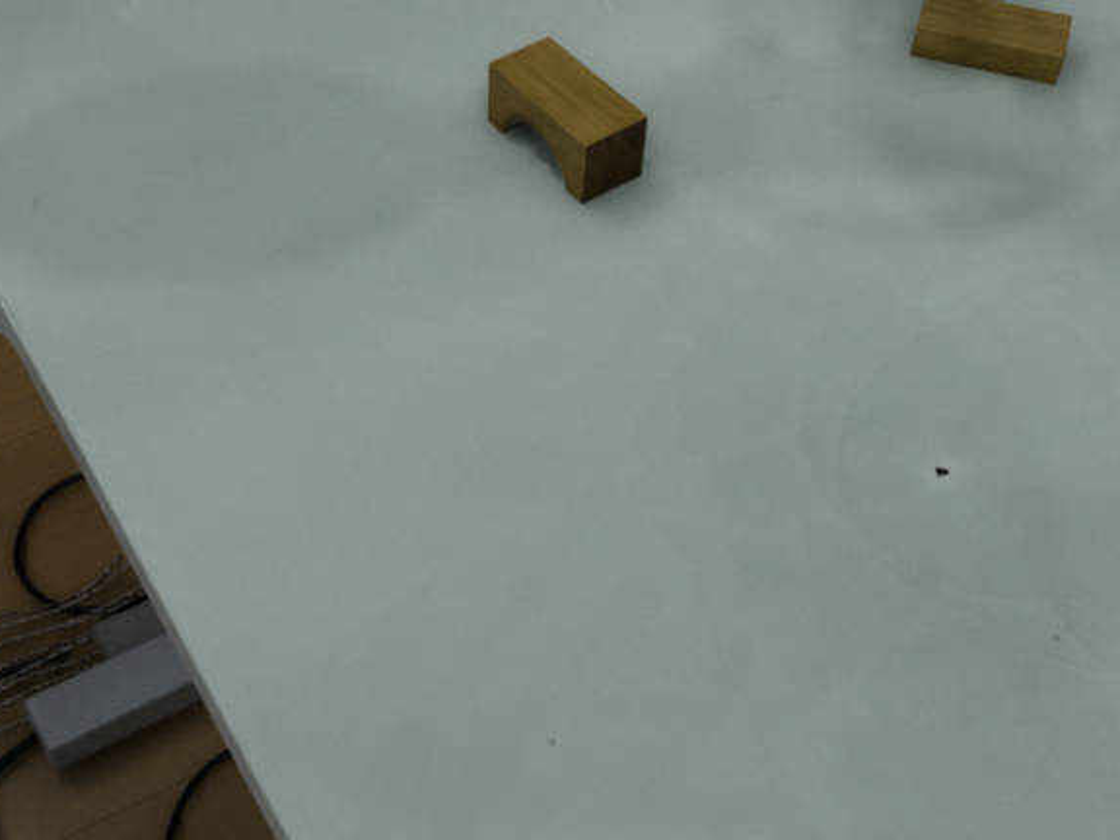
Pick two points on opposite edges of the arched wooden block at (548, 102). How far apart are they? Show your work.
Real size ≈ 6.8 cm
Opposite edges: (498, 58), (634, 178)
Size in pixels = √((634 − 498)² + (178 − 58)²) = 181 px
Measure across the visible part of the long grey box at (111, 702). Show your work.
Real size ≈ 6.1 cm
Opposite edges: (93, 667), (128, 735)
Size in pixels = √((128 − 93)² + (735 − 667)²) = 76 px
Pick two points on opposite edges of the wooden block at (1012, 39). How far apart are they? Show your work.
Real size ≈ 5.8 cm
Opposite edges: (918, 20), (1065, 51)
Size in pixels = √((1065 − 918)² + (51 − 20)²) = 150 px
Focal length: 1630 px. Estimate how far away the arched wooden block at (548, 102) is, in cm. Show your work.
Distance = focal length × real size / size in pixels = 1630 × 6.8 / 181 = 61.2 cm
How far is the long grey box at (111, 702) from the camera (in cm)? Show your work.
Distance = focal length × real size / size in pixels = 1630 × 6.1 / 76 = 130.8 cm
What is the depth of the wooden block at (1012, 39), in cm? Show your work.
Distance = focal length × real size / size in pixels = 1630 × 5.8 / 150 = 63.0 cm
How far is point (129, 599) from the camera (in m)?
1.379
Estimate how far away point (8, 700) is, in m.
1.305
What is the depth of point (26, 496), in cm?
146.7
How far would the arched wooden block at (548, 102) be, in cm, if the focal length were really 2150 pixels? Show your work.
Distance = focal length × real size / size in pixels = 2150 × 6.8 / 181 = 80.8 cm
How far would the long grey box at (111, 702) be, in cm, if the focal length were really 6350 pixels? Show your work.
Distance = focal length × real size / size in pixels = 6350 × 6.1 / 76 = 509.7 cm
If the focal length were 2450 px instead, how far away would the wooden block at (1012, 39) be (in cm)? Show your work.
Distance = focal length × real size / size in pixels = 2450 × 5.8 / 150 = 94.7 cm
